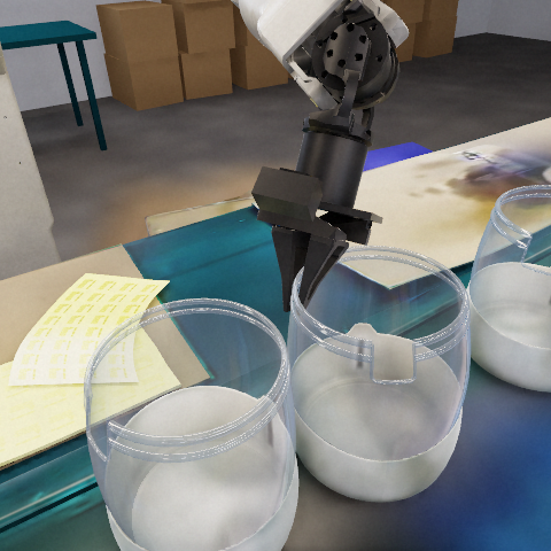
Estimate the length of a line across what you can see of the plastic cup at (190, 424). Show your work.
True span ~ 16.6 cm
Endpoints: (86, 424), (295, 424)
Apparent span = 295 - 86 = 209 px
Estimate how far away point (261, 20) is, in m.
0.498
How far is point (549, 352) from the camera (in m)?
0.517
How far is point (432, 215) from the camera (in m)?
0.892
